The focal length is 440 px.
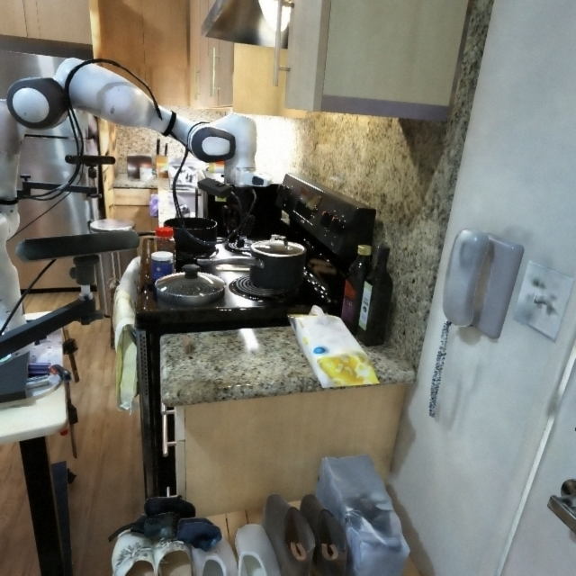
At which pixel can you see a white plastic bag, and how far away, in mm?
(322, 332), 1130 mm

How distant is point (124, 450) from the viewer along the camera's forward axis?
6.433 feet

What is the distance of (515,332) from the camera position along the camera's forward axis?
80.2cm

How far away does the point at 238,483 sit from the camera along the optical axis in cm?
113.9

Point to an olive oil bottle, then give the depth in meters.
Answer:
(356, 278), 1.195 meters

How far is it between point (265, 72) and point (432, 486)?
153.7 cm

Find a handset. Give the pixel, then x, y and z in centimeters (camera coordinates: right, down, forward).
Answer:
[457,291], at (32.2, 0.6, 84.1)

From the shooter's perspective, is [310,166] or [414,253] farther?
[310,166]

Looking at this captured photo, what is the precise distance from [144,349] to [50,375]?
0.240 meters

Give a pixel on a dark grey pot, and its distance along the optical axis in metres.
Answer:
[276,268], 1.331 metres

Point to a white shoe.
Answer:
(250, 538)

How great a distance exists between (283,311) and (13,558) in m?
1.236

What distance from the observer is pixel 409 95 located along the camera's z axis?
0.892 metres

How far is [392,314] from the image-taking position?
1197 millimetres

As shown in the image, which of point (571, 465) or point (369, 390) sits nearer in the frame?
point (571, 465)

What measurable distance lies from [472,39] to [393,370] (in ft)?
2.407

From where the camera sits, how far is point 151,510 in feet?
3.387

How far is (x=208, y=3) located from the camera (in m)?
2.308

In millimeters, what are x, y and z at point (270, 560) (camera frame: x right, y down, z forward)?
(-39, 609, 990)

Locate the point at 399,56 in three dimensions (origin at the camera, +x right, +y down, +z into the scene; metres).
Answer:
(0.216, -0.449, 0.858)

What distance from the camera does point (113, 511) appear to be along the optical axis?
166.2 cm

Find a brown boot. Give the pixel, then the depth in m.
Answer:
[276,521], 1.007 m

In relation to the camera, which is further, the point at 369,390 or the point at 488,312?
the point at 369,390
